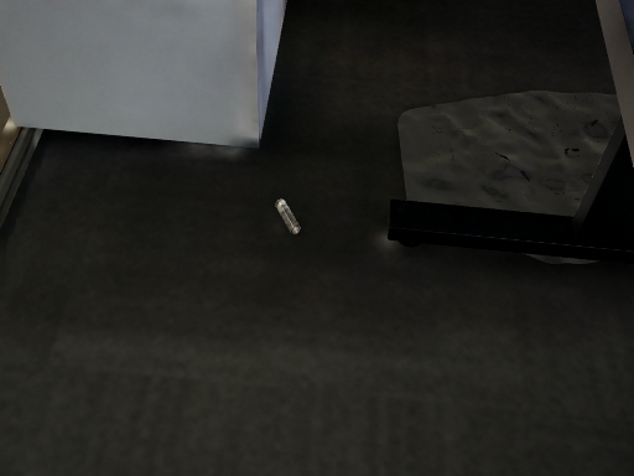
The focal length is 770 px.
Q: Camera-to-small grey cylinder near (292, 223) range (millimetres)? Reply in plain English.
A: The small grey cylinder near (292, 223) sits about 1125 millimeters away.
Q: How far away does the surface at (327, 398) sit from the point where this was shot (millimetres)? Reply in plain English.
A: The camera is 966 millimeters from the surface at (327, 398).
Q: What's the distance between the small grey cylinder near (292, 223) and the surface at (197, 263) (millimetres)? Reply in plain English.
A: They're about 150 millimeters apart.
